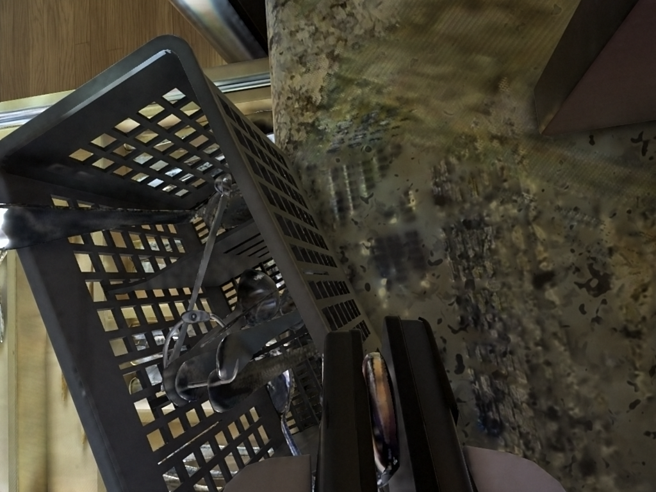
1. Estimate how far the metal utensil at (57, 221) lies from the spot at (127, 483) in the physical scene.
about 10.2 cm
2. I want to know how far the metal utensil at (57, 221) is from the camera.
about 18.0 cm
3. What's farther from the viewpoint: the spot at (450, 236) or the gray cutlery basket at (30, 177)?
the spot at (450, 236)
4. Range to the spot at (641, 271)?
about 26.1 cm
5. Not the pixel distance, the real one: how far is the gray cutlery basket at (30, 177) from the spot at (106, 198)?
about 4.6 cm
